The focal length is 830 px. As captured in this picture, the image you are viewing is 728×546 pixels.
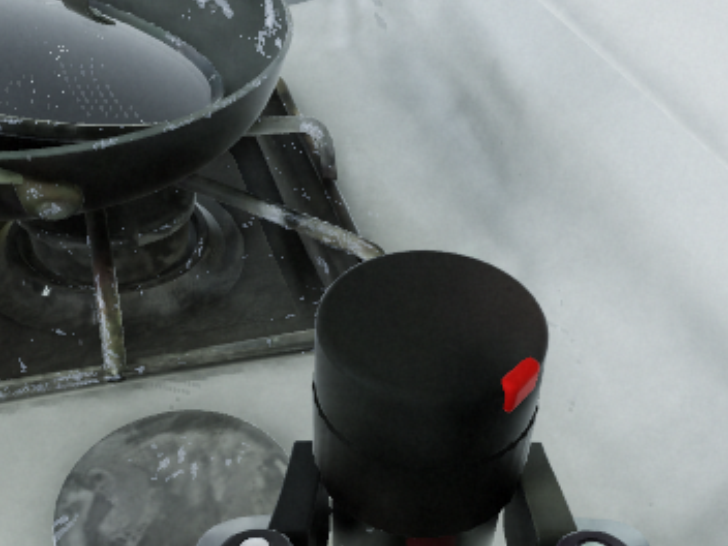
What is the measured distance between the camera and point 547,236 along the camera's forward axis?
34.1cm

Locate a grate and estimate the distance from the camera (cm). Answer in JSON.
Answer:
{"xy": [307, 129], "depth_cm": 37.6}

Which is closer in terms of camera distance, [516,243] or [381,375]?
[381,375]

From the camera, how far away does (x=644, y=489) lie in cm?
26.8

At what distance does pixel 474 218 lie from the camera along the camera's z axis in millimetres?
377

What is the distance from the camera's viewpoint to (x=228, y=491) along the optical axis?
0.25 metres

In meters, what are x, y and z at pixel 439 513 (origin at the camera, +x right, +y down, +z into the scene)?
(0.013, 0.042, 0.140)

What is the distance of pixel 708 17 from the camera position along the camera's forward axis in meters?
0.20

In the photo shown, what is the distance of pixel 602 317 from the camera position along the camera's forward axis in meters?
0.31

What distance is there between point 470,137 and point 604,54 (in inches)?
6.48

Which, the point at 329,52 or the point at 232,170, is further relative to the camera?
the point at 329,52

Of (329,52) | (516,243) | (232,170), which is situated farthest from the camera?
(329,52)

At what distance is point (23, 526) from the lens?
0.25 meters

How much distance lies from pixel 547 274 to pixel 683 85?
142mm

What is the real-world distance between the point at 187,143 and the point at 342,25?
0.26m

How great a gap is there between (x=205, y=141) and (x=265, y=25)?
0.10 meters

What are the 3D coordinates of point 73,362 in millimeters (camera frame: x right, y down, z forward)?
(-111, 35, 320)

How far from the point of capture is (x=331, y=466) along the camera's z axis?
14.5cm
